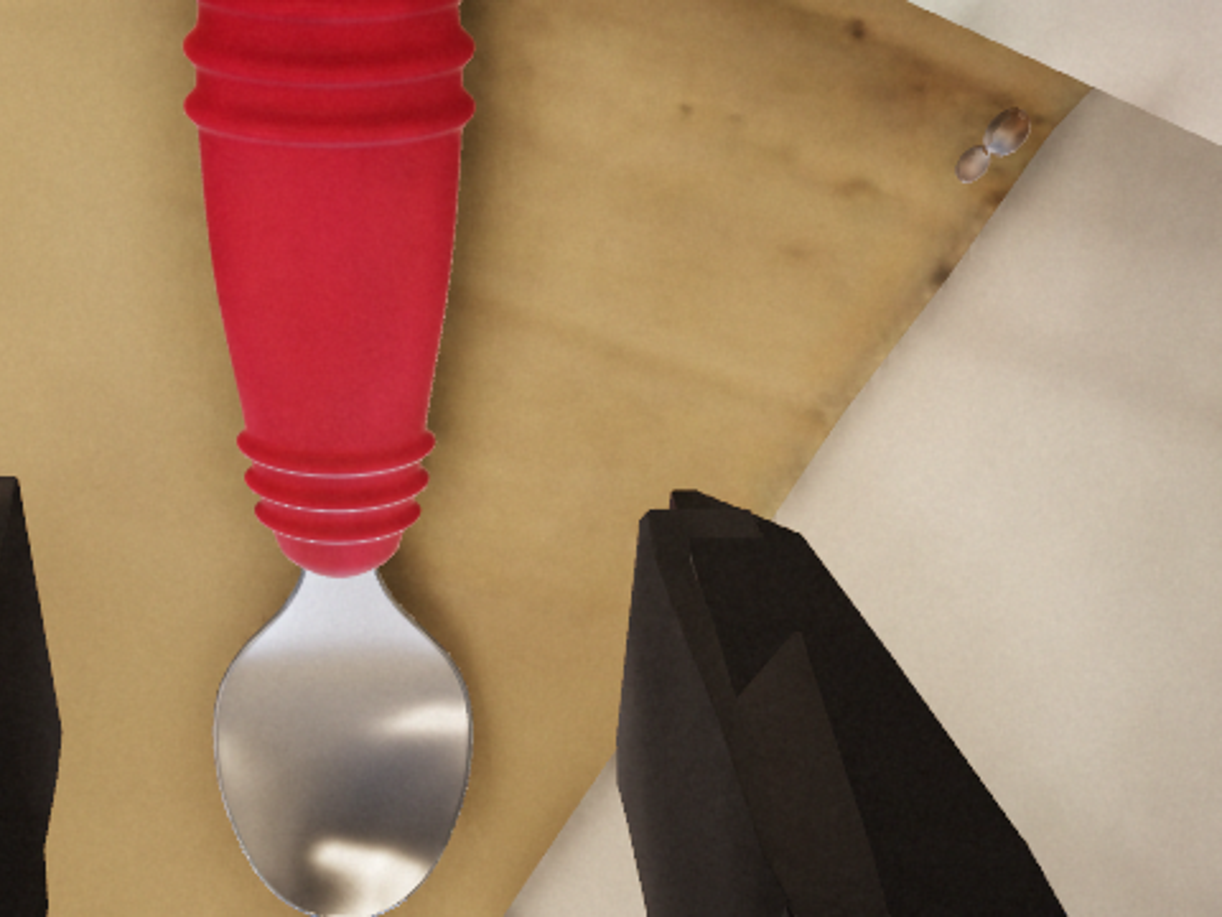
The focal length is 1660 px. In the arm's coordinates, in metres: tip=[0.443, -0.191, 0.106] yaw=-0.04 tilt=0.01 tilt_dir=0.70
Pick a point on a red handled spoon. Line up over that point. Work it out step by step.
Red handled spoon: at (383, 87)
Spot straight below the gripper: (350, 304)
Offset right in the image: about 0.003 m
Offset up in the image: about 0.020 m
Image right, in the arm's axes = (cos(yaw), sin(yaw)) = (cos(-0.04), sin(-0.04)) = (0.999, -0.040)
Image up, in the arm's axes = (-sin(yaw), cos(yaw)) = (0.040, 0.999)
Move = offset right * image right + offset up * image up = 0.003 * (0.999, -0.040) + 0.020 * (0.040, 0.999) = (0.004, 0.020) m
Target = tip + move = (0.443, -0.191) + (0.004, 0.020) = (0.447, -0.171) m
Distance to move = sqrt(0.004^2 + 0.020^2) = 0.02040 m
Lined up before moving (within 0.02 m)? 0.02040 >= 0.02, so no
